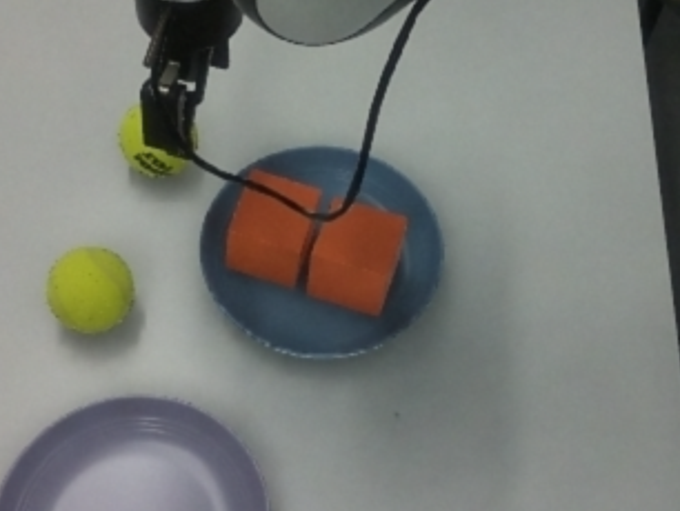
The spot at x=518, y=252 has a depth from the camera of 0.970 m.
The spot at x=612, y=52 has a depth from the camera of 1.086 m.
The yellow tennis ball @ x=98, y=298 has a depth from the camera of 0.864 m.
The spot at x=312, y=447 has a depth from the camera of 0.874 m.
